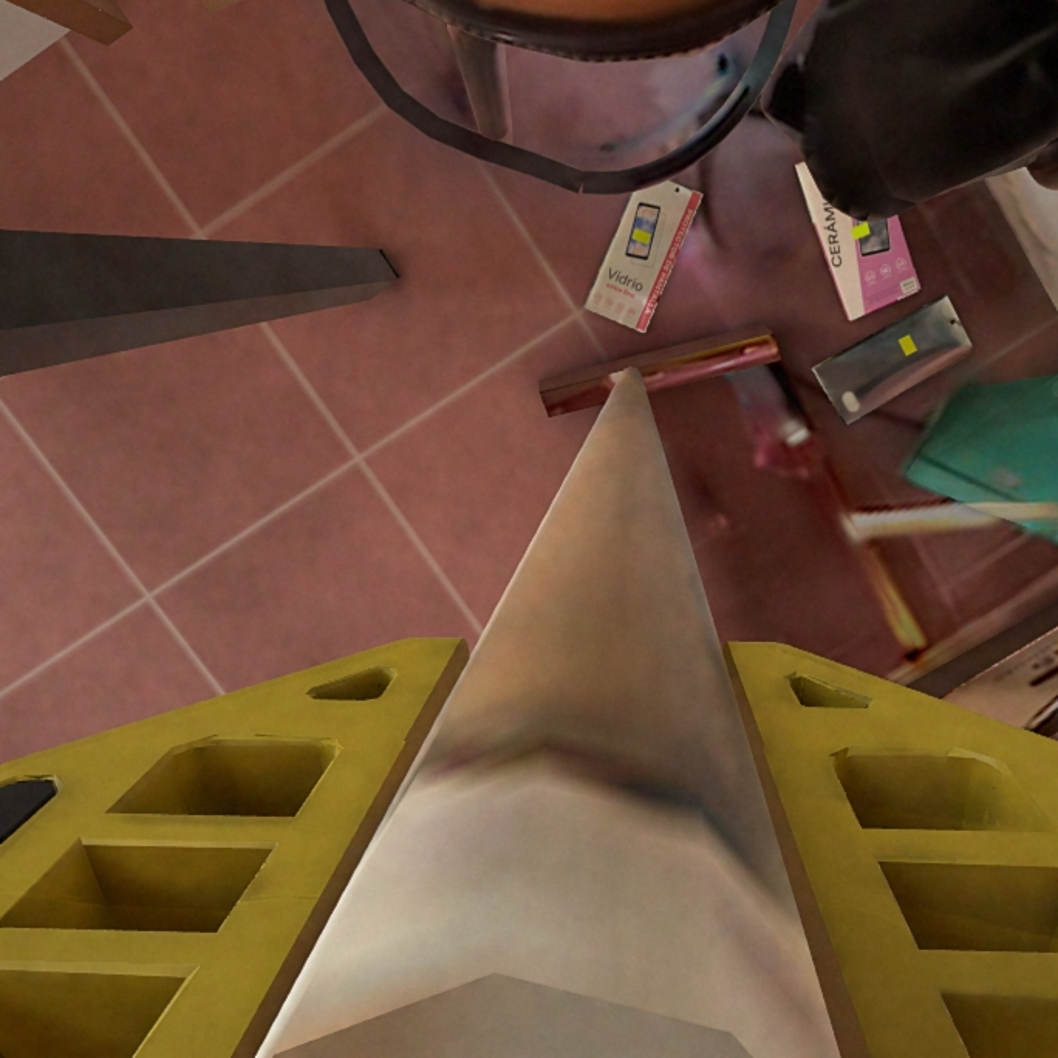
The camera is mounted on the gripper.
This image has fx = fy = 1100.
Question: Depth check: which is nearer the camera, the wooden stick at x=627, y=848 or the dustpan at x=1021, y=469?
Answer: the wooden stick

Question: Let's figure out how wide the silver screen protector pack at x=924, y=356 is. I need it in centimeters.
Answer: 8 cm

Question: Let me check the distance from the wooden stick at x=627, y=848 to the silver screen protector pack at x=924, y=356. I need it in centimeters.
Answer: 131 cm

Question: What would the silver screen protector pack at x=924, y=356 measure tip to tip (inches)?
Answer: 7 in

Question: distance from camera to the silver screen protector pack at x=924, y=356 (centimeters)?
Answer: 129 cm

